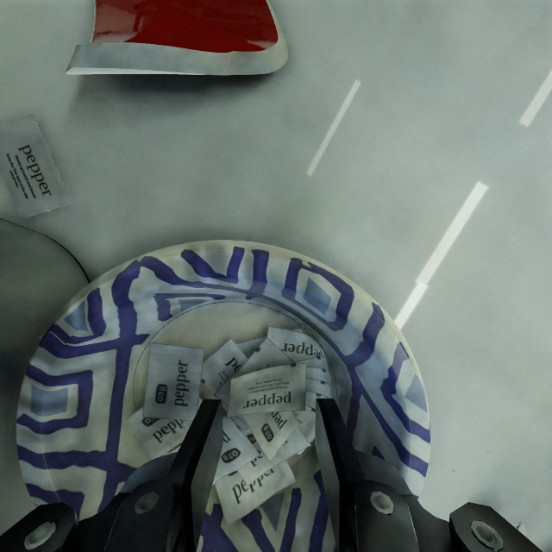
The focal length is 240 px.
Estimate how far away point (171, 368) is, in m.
0.12
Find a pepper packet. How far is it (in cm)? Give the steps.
Pixel: (251, 387)
Edge pixels: (229, 394), (305, 386)
Span in pixels = sqrt((305 - 229)**2 + (394 - 386)**2) = 76 px
Actual span ~ 3.4 cm
Distance from the camera = focal length * actual span / span in pixels = 240 * 3.4 / 76 = 10.7 cm
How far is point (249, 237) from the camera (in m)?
0.11
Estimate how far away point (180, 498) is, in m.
0.06
